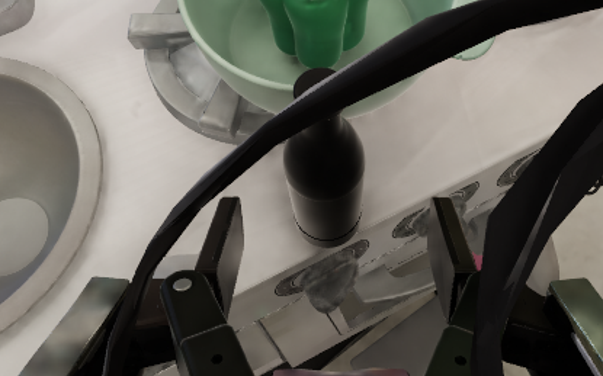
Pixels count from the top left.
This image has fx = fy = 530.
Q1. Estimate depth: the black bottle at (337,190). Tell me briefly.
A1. 0.192 m, roughly.

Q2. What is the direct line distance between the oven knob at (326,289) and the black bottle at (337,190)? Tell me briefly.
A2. Roughly 0.109 m.

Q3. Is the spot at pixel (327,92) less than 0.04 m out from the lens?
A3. no

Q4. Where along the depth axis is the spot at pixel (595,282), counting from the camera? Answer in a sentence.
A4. It's 1.119 m away.

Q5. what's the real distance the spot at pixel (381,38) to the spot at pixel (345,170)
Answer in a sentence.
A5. The distance is about 0.097 m.

